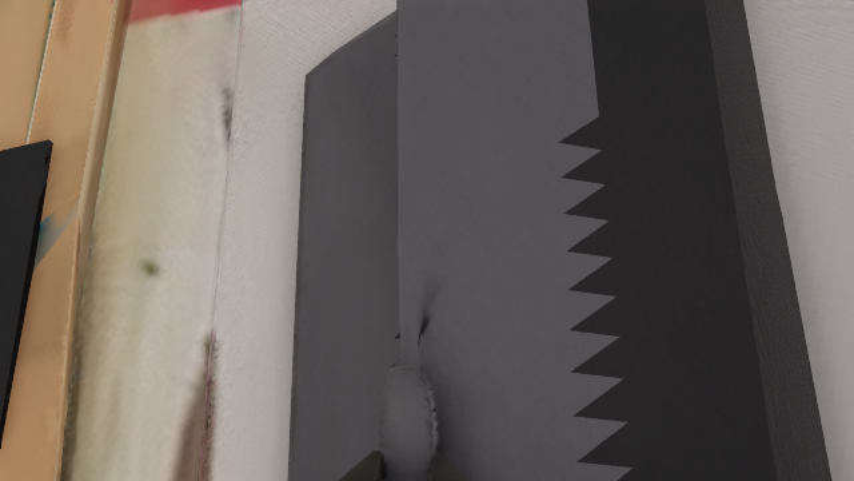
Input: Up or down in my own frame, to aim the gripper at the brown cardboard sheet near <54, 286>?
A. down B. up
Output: A
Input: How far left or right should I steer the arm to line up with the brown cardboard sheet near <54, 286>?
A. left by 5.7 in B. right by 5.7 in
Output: A
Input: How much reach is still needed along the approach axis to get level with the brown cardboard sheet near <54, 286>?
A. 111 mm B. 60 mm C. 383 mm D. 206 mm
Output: D
